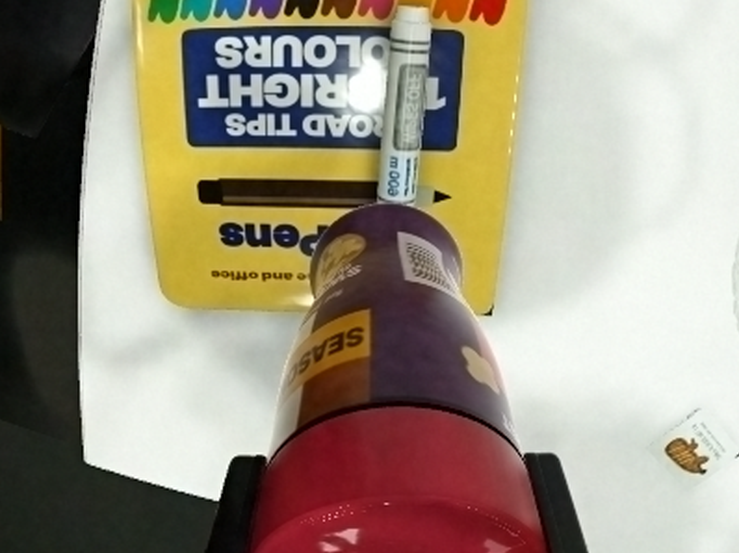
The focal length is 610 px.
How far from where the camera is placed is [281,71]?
23.4 cm

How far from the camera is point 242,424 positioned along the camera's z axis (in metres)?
0.35

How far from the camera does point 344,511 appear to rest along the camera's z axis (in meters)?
0.08

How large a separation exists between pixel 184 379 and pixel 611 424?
0.815 feet

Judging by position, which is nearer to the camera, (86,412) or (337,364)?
(337,364)

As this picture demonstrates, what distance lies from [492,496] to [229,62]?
20.5 cm

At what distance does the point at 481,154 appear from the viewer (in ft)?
0.82

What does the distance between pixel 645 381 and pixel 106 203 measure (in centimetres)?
30.4

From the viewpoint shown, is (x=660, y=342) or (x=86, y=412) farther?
(x=86, y=412)

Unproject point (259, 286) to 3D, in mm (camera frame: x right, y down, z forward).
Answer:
(-51, 5, 282)

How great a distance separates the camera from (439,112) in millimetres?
240

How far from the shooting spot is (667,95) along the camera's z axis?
24.8 centimetres

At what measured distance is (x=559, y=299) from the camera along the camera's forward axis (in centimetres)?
29.9

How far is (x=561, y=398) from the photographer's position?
1.075 ft

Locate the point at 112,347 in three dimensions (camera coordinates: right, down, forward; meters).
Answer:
(-0.145, 0.041, 0.325)

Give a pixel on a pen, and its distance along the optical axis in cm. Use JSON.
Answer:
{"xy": [409, 145], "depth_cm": 23.2}

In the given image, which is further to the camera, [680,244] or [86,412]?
[86,412]
